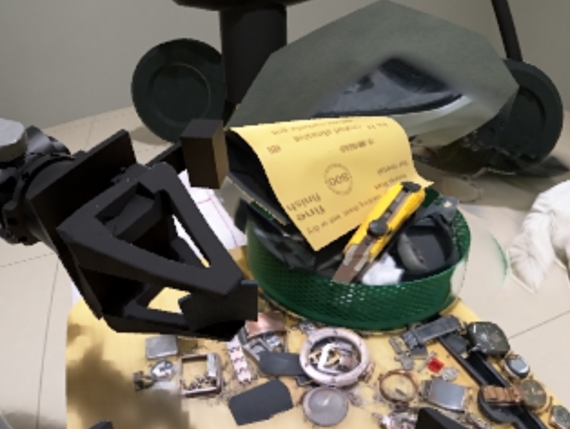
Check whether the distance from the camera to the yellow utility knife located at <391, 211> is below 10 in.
Nope.
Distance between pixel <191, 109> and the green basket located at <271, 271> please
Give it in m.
Approx. 1.296 m.
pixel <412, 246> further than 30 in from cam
Nope.
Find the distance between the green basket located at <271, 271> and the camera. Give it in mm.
Approx. 421 mm.
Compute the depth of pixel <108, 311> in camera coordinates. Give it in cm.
Approx. 20.4 cm.
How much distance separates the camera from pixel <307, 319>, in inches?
Approx. 16.0 in.
